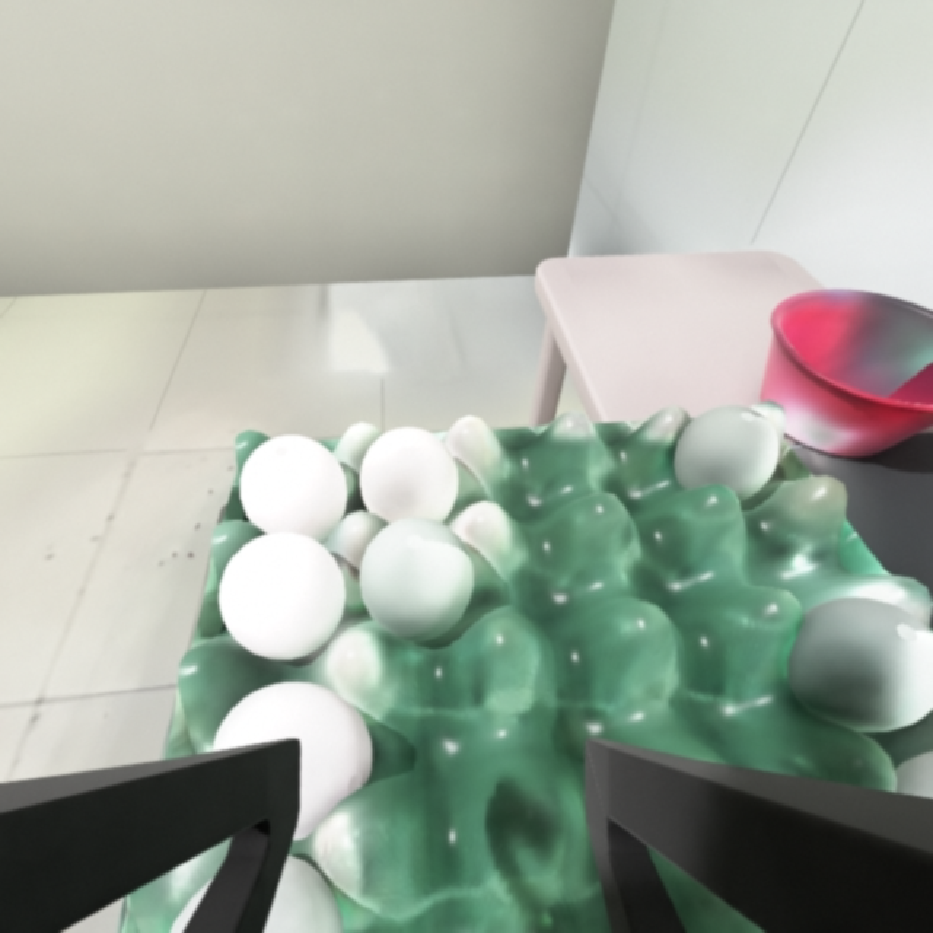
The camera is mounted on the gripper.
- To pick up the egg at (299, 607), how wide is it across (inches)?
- I'd put it at 1.6 inches.
